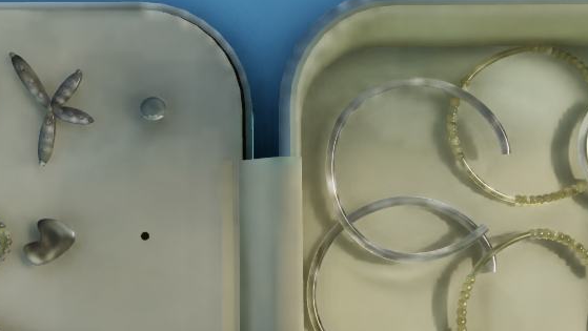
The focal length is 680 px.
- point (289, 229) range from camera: 14.1 centimeters
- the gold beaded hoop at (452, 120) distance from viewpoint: 16.7 centimeters
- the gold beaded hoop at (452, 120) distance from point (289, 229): 5.4 centimeters
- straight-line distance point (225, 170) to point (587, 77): 9.4 centimeters
